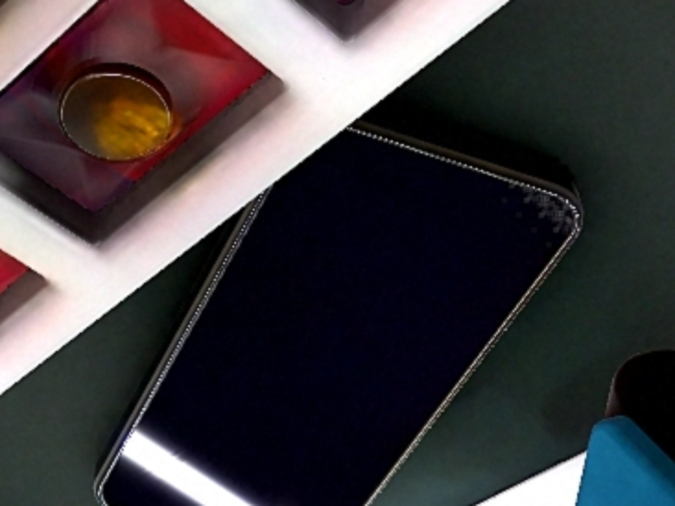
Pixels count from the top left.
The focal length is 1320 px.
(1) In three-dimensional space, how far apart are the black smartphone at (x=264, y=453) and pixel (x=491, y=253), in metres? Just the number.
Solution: 0.092
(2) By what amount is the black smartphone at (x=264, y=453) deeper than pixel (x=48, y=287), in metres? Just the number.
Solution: 0.100
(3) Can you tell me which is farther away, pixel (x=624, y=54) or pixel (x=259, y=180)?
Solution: pixel (x=624, y=54)
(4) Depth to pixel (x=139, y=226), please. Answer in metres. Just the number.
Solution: 0.262
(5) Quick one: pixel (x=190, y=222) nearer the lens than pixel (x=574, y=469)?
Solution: yes
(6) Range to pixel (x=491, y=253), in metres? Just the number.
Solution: 0.325
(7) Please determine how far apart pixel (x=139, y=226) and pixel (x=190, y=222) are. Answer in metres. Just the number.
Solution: 0.010
